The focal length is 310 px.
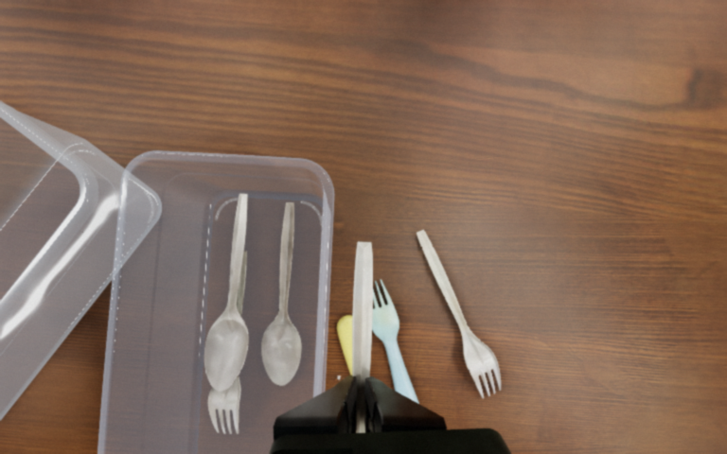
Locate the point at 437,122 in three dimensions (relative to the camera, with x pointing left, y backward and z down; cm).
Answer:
(-7.1, -30.1, -10.0)

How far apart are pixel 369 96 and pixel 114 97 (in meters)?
0.240

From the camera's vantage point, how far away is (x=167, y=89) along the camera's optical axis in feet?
0.972

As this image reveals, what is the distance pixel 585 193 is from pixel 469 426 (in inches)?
9.71

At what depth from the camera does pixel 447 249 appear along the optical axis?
29.8cm

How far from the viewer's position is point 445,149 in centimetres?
30.1

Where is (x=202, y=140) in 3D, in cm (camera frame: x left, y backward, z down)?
(15.2, -29.6, -8.2)

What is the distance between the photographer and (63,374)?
11.27 inches

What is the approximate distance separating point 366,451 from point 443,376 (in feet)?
0.761

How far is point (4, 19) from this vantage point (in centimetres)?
29.5

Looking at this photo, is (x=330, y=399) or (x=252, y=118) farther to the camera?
(x=252, y=118)

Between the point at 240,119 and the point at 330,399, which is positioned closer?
the point at 330,399

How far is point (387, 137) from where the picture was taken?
0.300 m

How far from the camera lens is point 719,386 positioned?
0.300 m

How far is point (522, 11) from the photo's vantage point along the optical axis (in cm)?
30.7

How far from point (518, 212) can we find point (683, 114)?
0.627 feet

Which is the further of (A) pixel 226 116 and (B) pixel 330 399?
(A) pixel 226 116
